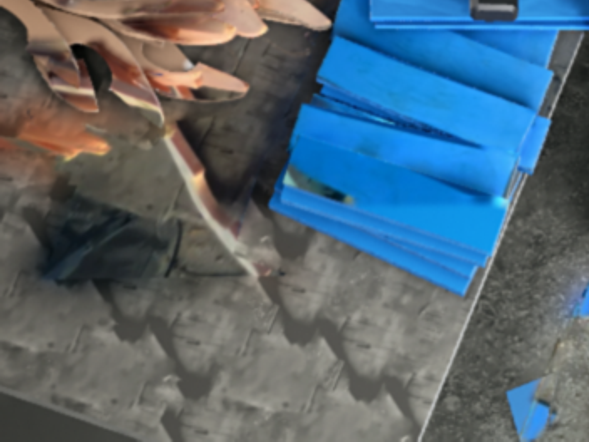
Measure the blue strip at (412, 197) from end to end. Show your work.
Real span ≈ 28.9 cm
Edge pixels: (290, 157), (500, 227)
Apparent span = √((500 − 290)² + (227 − 157)²) = 221 px
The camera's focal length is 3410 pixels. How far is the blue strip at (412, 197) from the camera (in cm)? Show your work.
Depth = focal length × real span / apparent span = 3410 × 28.9 / 221 = 445.9 cm
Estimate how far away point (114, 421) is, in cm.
430.2
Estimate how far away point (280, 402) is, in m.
4.309
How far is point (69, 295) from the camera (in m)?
4.381
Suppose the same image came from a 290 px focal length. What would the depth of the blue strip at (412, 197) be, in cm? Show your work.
Depth = focal length × real span / apparent span = 290 × 28.9 / 221 = 37.9 cm
